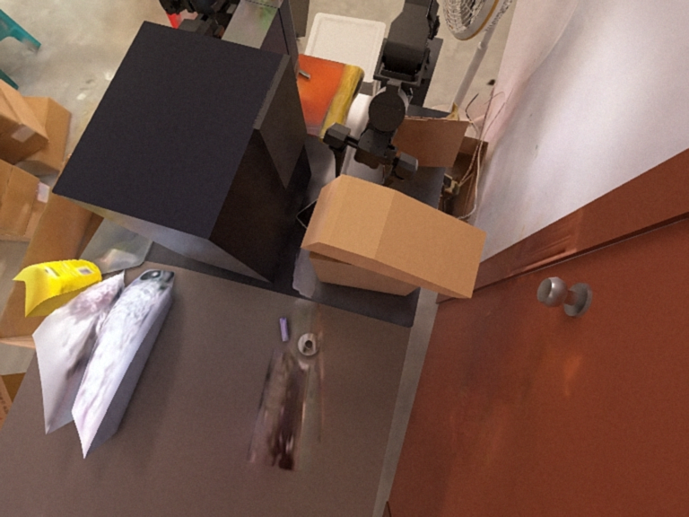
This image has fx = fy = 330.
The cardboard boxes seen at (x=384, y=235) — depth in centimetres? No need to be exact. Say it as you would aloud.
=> Forty-seven centimetres
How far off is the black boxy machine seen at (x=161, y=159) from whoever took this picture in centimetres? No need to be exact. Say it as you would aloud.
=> Forty-four centimetres
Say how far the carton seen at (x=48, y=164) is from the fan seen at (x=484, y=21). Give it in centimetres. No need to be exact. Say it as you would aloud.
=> One hundred ninety-two centimetres
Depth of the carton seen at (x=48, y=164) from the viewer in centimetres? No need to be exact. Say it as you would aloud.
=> One hundred fifty-seven centimetres
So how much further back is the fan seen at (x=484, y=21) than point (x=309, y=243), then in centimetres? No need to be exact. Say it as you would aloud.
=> Thirty-nine centimetres
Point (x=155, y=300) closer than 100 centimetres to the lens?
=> Yes
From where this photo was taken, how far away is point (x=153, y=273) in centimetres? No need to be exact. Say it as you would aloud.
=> Seventy-eight centimetres
